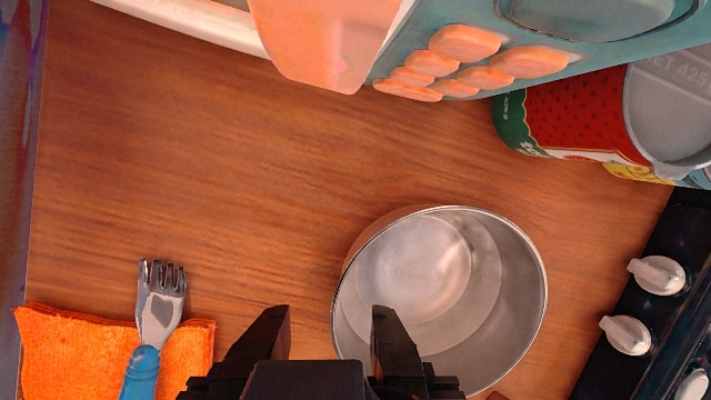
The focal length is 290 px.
- Could you estimate how far the spot at pixel (516, 250) is from the camera in mm? Tell me briefly.
- 162 millimeters.
- The spot at pixel (332, 286) and the spot at pixel (286, 110): which one is nearer to the camera? Tell me briefly.
- The spot at pixel (286, 110) sits closer.
- What depth does the camera see the blue handled fork at (158, 325) at in mm? Tell me briefly.
- Maybe 174 millimeters.
